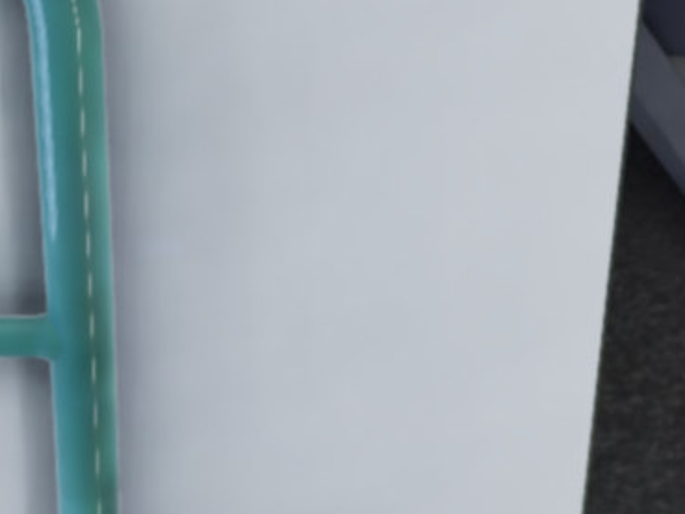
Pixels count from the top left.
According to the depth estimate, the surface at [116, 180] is four inches from the camera.
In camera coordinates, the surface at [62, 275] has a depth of four inches.
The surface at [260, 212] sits four inches from the camera.
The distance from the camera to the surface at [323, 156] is four inches.
